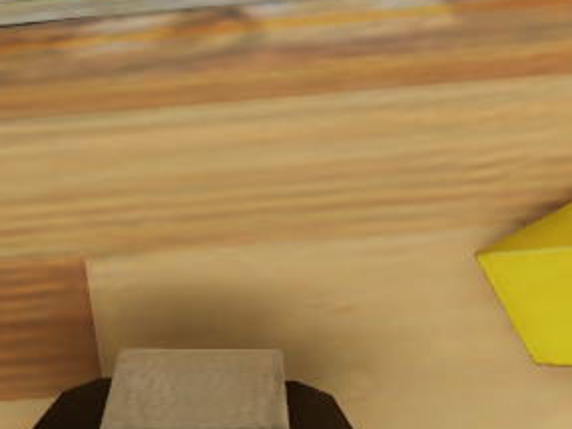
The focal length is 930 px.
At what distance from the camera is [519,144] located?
0.183 m

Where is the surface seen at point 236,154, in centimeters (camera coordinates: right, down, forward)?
(-1.0, -1.2, 18.1)

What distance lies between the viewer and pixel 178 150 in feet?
0.590

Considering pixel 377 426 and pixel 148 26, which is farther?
pixel 377 426

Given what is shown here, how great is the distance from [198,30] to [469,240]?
6.8cm

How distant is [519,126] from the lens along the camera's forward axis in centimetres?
18.1

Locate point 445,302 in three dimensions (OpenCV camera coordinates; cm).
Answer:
(3.3, 1.8, 19.3)

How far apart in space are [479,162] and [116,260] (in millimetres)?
75

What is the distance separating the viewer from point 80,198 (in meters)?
0.182

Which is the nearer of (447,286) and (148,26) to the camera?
(148,26)

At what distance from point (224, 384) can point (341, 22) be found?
69mm

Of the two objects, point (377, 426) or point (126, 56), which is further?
point (377, 426)

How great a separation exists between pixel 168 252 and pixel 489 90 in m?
0.070

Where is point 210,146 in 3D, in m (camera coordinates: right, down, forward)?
(-0.015, -0.013, 0.180)

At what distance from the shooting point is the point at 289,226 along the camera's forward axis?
0.186 metres

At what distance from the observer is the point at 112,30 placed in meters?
0.172

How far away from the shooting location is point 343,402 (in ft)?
0.656

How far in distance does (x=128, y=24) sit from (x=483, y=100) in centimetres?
6.9

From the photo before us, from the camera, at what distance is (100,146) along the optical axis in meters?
0.179

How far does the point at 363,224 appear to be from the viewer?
18.7 cm

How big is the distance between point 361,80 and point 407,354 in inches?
2.33
